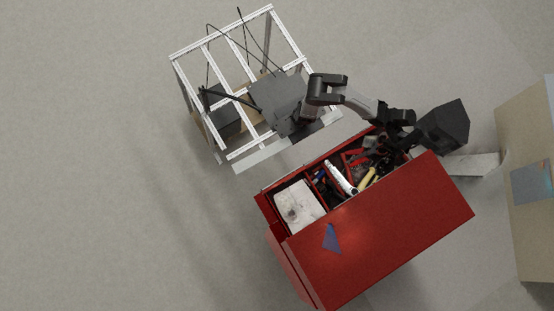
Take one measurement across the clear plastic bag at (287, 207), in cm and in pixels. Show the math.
Actual size ≈ 11.8 cm
Opposite edges: (280, 191), (295, 222)
Size in pixels = √((295 - 280)² + (222 - 191)²) = 34 px
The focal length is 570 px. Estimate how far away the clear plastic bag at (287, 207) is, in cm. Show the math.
Depth = focal length · actual size / size in pixels = 570 · 11.8 / 34 = 197.8 cm
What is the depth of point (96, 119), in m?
2.962
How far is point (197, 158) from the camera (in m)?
2.941
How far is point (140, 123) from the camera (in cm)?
297.4
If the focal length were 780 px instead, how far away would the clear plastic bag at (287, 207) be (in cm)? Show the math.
Depth = focal length · actual size / size in pixels = 780 · 11.8 / 34 = 270.7 cm
